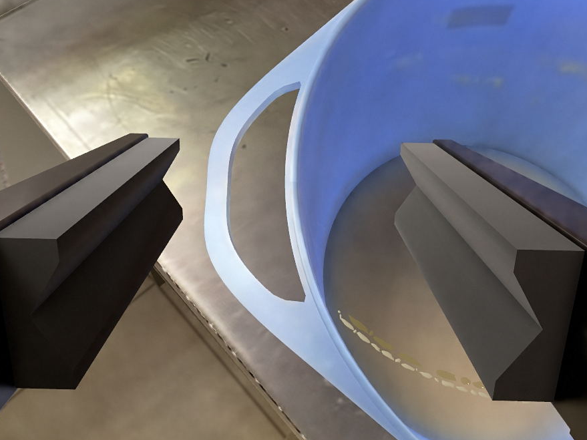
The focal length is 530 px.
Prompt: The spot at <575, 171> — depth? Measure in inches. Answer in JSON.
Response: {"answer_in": 16.2}

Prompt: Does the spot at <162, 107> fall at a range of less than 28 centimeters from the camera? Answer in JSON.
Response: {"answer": false}

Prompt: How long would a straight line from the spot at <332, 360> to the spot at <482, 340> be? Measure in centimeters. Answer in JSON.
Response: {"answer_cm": 13.3}

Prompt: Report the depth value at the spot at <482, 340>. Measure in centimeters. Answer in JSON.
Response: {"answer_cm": 7.1}

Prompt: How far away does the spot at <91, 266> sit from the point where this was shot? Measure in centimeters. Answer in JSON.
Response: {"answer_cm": 7.9}

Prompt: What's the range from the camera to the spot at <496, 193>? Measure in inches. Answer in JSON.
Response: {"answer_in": 3.2}

